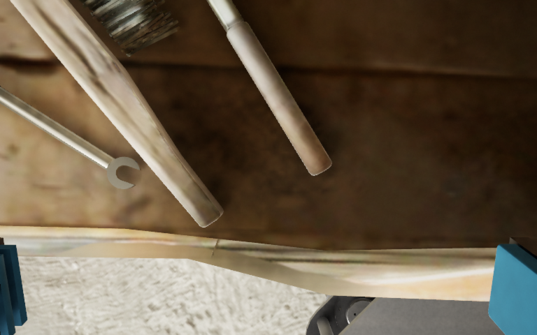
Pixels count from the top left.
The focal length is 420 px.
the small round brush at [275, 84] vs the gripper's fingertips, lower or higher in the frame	higher
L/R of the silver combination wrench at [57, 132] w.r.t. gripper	left
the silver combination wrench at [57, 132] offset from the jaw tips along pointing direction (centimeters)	19.2
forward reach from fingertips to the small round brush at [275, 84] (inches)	7.5
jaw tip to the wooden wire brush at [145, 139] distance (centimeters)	18.9
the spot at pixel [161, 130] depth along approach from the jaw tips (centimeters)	18.6
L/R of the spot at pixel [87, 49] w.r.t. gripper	left
